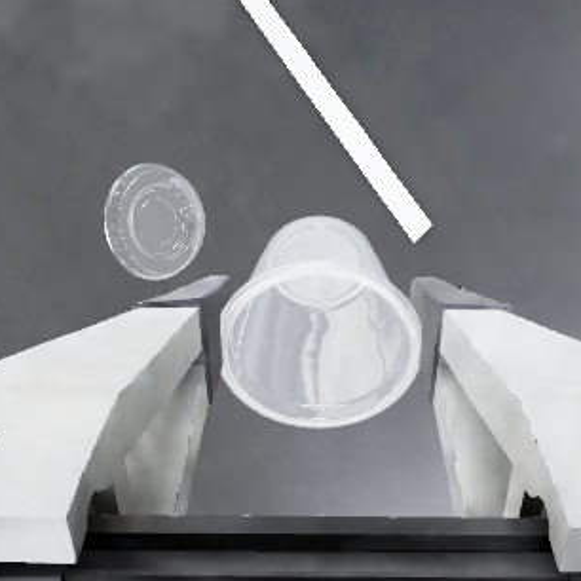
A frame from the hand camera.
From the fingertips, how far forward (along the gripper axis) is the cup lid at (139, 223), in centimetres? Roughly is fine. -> 14
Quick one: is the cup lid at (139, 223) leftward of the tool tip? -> Yes.
